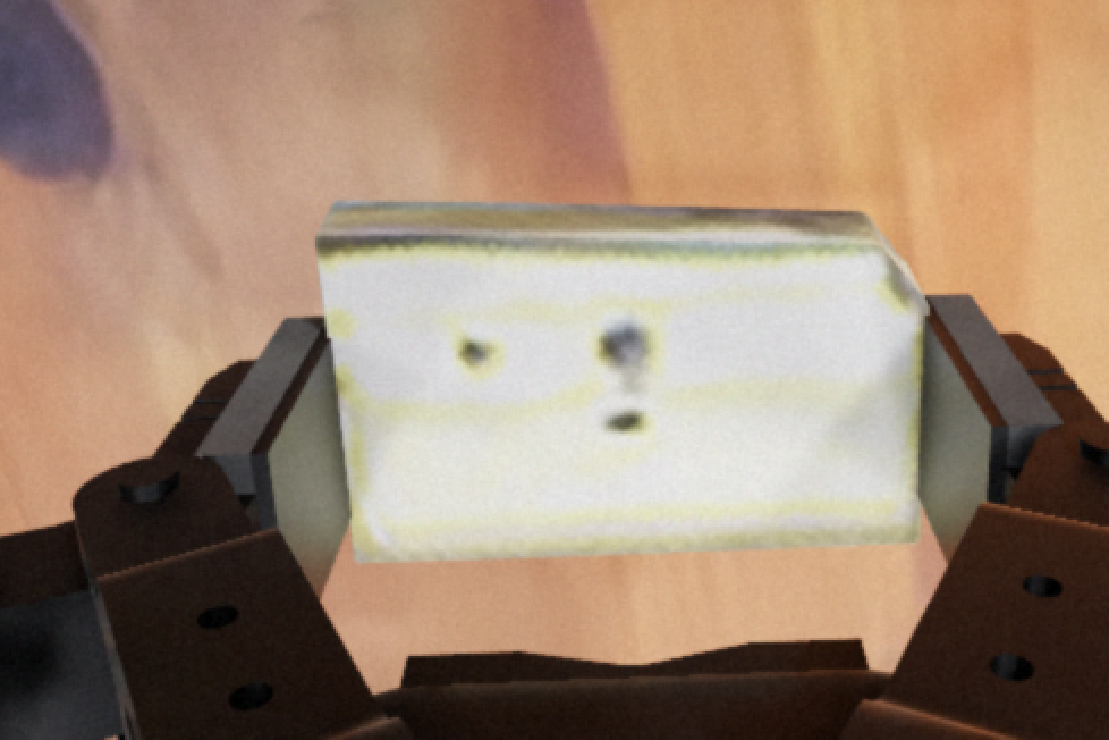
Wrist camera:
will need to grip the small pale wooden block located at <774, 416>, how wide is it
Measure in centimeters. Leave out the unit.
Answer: 4.0
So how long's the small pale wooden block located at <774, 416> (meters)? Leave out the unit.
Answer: 0.065
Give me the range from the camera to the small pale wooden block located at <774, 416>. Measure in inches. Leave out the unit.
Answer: 5.7
